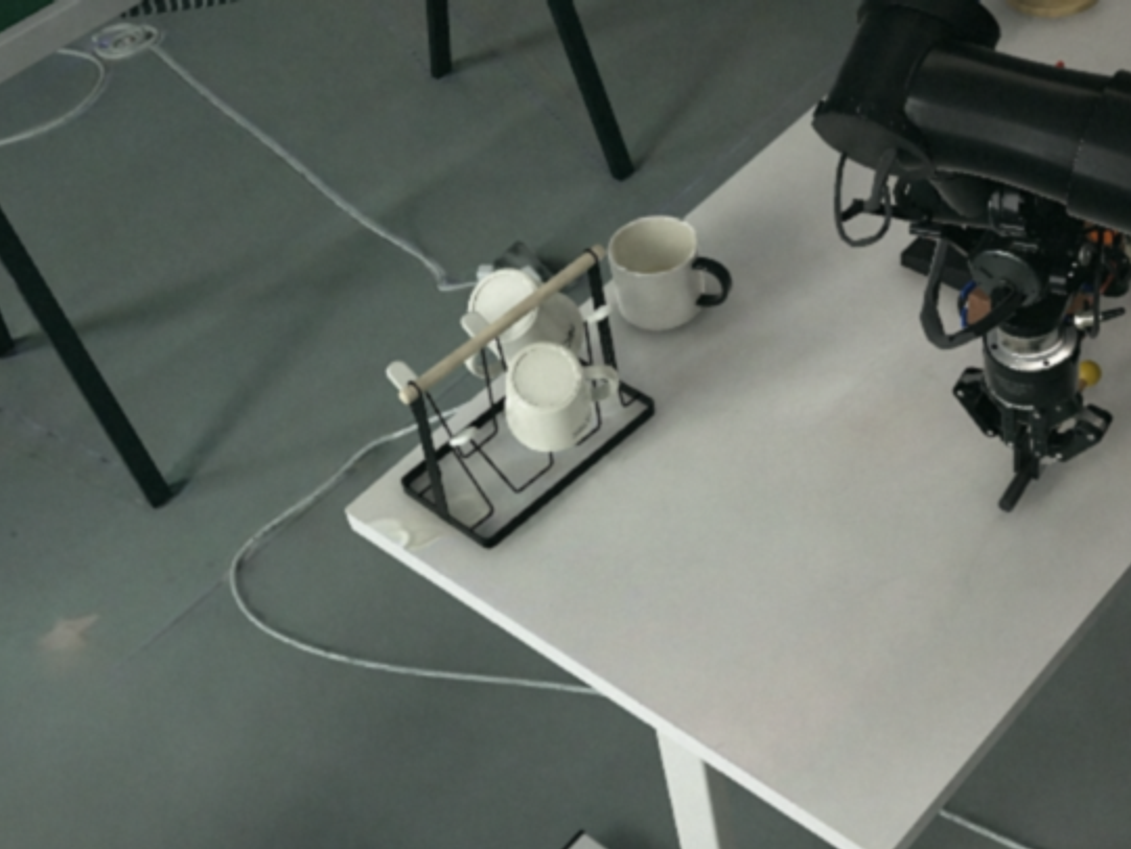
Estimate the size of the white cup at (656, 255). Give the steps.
Physical size ≈ 11.0 cm
Opposite edges: (638, 219), (688, 319)
Apparent size = √((688 - 638)² + (319 - 219)²) = 112 px
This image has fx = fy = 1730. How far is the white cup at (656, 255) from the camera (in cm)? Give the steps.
Distance = focal length × physical size / apparent size = 1730 × 11.0 / 112 = 169.9 cm
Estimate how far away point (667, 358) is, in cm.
166.4
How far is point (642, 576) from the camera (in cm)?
149.2
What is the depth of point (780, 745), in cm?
136.0
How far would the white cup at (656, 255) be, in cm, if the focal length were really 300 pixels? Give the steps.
Distance = focal length × physical size / apparent size = 300 × 11.0 / 112 = 29.5 cm
